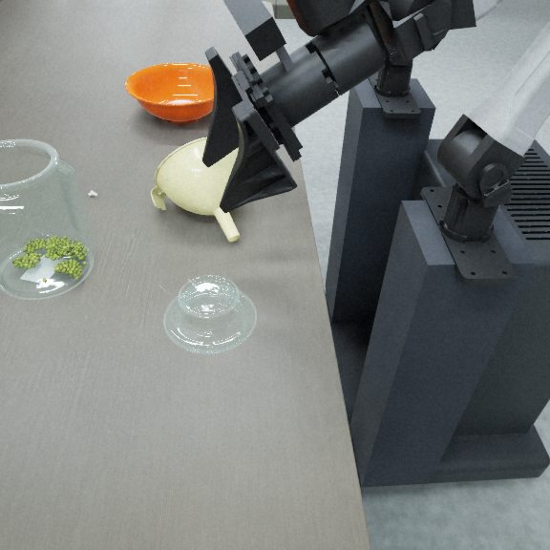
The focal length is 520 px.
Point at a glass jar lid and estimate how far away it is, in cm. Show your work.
Location: (204, 317)
Opposite edges: (181, 348), (237, 288)
Apparent size = √((237 − 181)² + (348 − 288)²) = 82 px
Actual size ≈ 8.0 cm
Depth = focal length × actual size ÷ apparent size = 520 × 8.0 ÷ 82 = 50.7 cm
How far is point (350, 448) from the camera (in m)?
0.451
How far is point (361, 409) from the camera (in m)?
1.031
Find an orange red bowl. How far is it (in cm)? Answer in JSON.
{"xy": [174, 95], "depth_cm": 93.1}
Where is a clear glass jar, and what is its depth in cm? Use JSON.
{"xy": [25, 194], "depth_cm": 48.9}
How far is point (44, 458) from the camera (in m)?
0.432
